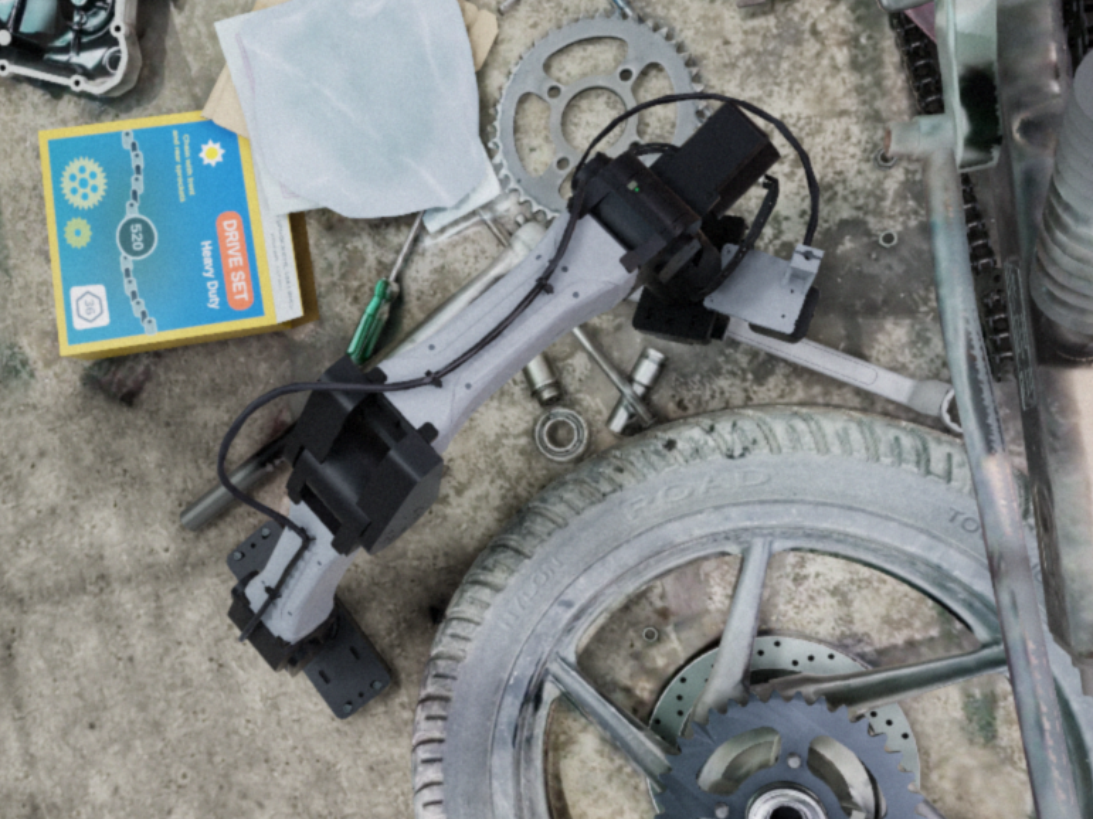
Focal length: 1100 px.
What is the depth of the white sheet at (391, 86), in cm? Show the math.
True size ≈ 20.8 cm
Edge pixels: (255, 109), (474, 73)
Apparent size = √((474 − 255)² + (109 − 73)²) = 222 px
Distance from the camera = focal length × true size ÷ apparent size = 1100 × 20.8 ÷ 222 = 103.1 cm
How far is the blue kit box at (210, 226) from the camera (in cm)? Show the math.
True size ≈ 26.1 cm
Edge pixels: (49, 247), (304, 215)
Apparent size = √((304 − 49)² + (247 − 215)²) = 257 px
Distance from the camera = focal length × true size ÷ apparent size = 1100 × 26.1 ÷ 257 = 111.7 cm
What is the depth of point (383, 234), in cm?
106.5
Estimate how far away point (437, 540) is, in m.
1.06
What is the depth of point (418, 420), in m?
0.67
